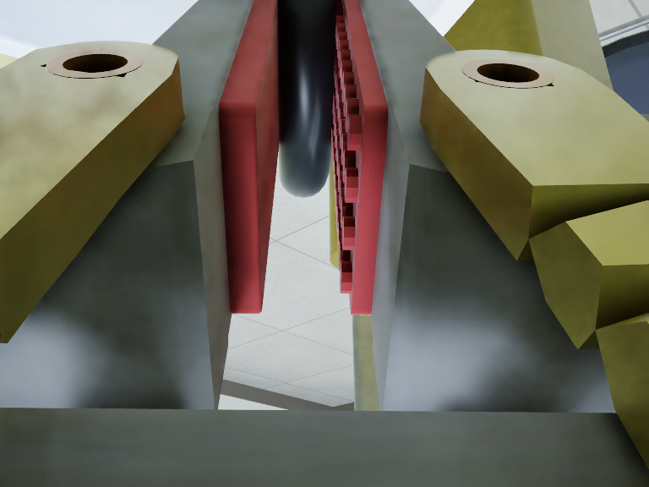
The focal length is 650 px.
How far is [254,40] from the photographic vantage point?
6.8cm

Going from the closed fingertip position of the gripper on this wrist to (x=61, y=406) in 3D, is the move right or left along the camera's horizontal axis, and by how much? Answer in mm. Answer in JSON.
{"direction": "left", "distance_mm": 18}

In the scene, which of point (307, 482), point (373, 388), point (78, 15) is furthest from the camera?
point (373, 388)

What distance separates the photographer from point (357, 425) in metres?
0.023

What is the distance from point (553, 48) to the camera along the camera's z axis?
0.345 meters

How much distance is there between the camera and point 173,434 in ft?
0.075

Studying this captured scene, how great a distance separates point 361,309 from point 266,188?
0.64 inches

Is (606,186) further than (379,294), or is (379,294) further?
(379,294)

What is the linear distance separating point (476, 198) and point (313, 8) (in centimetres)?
5.6

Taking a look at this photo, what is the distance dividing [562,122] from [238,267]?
33mm

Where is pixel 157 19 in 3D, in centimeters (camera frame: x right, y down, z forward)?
(-6.0, -8.0, 23.4)

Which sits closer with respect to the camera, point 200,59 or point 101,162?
point 101,162

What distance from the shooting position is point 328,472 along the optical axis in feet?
0.072

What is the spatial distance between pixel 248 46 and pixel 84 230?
0.040 metres

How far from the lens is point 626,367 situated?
0.022m

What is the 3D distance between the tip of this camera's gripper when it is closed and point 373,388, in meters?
0.245

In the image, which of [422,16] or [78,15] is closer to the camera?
[422,16]

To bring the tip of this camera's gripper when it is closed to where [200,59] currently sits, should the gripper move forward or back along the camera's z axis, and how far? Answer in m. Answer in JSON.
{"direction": "back", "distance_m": 0.044}

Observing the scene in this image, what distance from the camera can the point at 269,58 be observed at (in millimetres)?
69

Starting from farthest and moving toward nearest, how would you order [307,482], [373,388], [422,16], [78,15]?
[373,388]
[78,15]
[422,16]
[307,482]

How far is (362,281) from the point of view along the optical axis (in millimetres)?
61

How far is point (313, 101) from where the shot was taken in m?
0.089

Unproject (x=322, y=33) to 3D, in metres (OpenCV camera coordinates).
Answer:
(0.000, -0.027, 0.085)

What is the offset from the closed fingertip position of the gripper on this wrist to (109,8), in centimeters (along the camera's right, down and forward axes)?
(-7.2, -5.2, 12.4)

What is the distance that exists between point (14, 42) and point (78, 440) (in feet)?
0.720

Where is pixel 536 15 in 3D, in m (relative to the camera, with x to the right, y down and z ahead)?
(0.110, -0.119, 0.341)

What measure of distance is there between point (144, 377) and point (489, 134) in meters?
0.031
